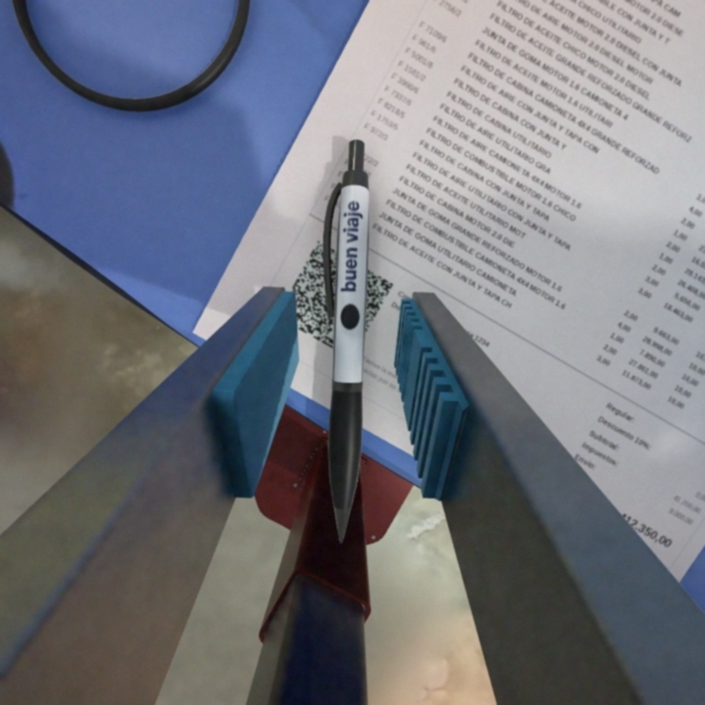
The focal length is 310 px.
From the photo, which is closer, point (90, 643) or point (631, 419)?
point (90, 643)

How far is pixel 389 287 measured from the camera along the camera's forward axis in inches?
4.22

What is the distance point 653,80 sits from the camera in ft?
0.339

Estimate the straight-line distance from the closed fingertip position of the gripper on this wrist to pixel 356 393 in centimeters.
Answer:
2.4

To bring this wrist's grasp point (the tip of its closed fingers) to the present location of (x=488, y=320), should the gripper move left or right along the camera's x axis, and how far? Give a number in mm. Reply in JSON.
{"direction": "right", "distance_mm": 50}

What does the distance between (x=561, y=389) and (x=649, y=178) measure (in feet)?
0.258

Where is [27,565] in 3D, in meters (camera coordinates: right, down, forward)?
(-0.022, 0.014, 0.021)

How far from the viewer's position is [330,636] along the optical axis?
405 mm

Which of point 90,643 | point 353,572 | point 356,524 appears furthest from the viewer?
point 356,524

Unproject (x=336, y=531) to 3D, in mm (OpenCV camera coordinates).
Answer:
(-32, 353, 605)

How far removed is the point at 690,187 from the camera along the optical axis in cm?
10.6

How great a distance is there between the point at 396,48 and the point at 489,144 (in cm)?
4.5

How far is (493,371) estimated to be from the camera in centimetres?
4.6

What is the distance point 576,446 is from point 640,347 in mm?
42

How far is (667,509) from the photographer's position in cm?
11.3

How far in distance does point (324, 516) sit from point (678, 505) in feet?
2.019

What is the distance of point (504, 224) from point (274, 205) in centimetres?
8.0

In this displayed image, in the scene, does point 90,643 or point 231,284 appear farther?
point 231,284

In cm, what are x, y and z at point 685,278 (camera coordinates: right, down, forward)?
(11.8, -2.6, 10.8)

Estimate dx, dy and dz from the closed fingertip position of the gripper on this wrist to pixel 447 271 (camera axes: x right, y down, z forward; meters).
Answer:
(0.035, -0.022, 0.021)

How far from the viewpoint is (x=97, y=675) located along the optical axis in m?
0.023

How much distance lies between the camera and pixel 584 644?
0.066 feet

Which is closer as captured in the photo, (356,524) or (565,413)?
(565,413)

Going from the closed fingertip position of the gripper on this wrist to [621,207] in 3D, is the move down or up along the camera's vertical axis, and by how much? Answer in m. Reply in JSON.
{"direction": "up", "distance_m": 0.044}

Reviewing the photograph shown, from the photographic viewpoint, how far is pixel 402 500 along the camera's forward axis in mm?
1021

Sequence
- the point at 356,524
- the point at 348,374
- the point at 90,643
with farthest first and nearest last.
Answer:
the point at 356,524 > the point at 348,374 > the point at 90,643
